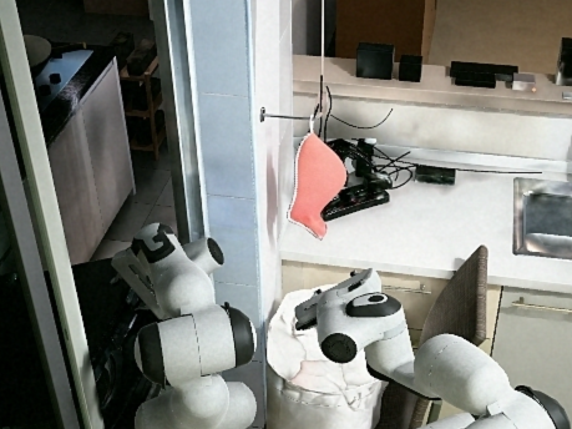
**Question:** Verify: the small black box seen at (x=411, y=64) has smaller depth from the camera than the point at (x=332, y=398). Return a boolean.
**Answer:** false

**Question:** Verify: the white laundry bag seen at (x=288, y=405) has smaller depth from the camera than the point at (x=509, y=167). Return a boolean.
**Answer:** true

**Question:** Verify: the flat box seen at (x=461, y=75) has smaller depth from the camera than the pink cloth seen at (x=323, y=186). Return a boolean.
**Answer:** false

**Question:** Verify: the point at (x=389, y=122) has smaller depth from the camera than the point at (x=111, y=110). Return a boolean.
**Answer:** true

**Question:** Verify: the power brick seen at (x=440, y=176) has smaller depth from the camera than the point at (x=299, y=323). Return a boolean.
**Answer:** false

**Question:** is the point at (x=386, y=417) closer than 340 centimetres to the camera
Return a boolean.
**Answer:** true

**Question:** distance from camera to the point at (x=294, y=321) in cm?
**Answer:** 260

